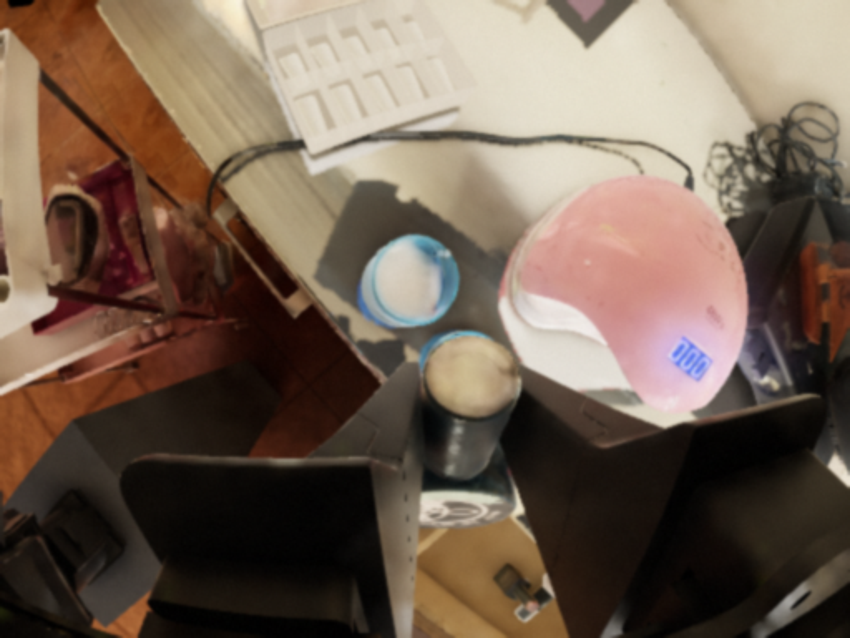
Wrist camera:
fingertips → the pink nail curing lamp near (671, 294) = 20 centimetres
the blue gel jar near (422, 288) vs the orange wooden sailing boat near (814, 331) closer to fingers = the blue gel jar
